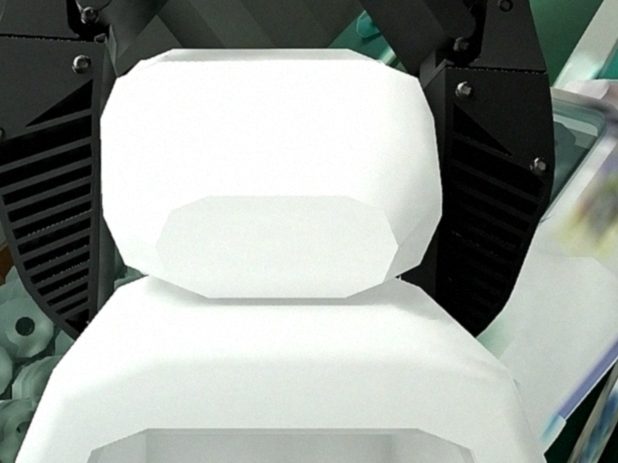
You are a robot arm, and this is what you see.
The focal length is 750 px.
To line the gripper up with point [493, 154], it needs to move 0.045 m to the right.
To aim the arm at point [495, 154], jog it 0.045 m to the right and 0.047 m up.
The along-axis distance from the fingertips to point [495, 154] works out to 0.030 m.
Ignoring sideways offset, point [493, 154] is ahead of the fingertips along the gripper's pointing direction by 0.030 m.
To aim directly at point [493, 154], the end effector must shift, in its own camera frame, up.
